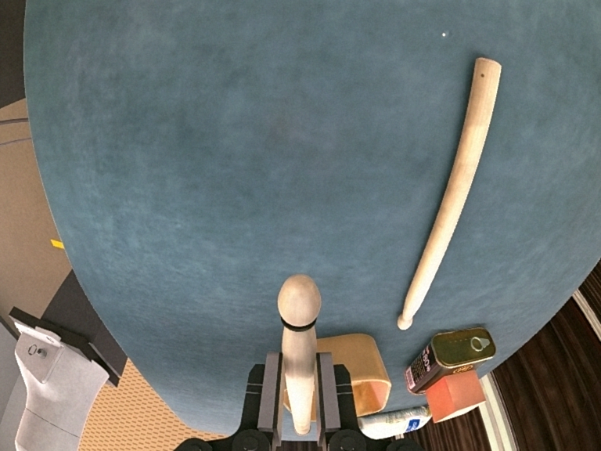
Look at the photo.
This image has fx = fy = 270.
Operator: Report the depth value at the wooden drumstick at x=304, y=314. [millimetres] Just the number.
Robot: 78
Operator: ok so the black tin can at x=466, y=353 and the spot at pixel x=365, y=159, which one is further away from the camera in this shot
Robot: black tin can at x=466, y=353
Operator: Any idea how far the light orange block at x=443, y=399 is from the wooden drumstick at x=304, y=314, in millimetres? Just the number.
Robot: 297
